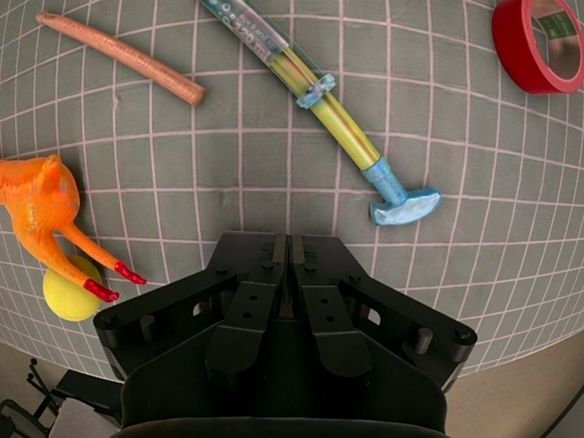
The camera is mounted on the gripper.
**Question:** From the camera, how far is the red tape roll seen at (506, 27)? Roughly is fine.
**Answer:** 15 cm

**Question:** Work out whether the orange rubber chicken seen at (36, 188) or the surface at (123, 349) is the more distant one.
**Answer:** the orange rubber chicken seen at (36, 188)

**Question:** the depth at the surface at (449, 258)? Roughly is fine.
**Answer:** 25 cm

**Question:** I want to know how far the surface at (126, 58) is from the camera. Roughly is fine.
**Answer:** 18 cm

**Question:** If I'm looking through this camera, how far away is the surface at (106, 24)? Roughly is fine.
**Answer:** 18 cm

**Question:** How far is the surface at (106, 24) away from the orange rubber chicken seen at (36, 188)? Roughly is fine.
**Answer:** 16 cm

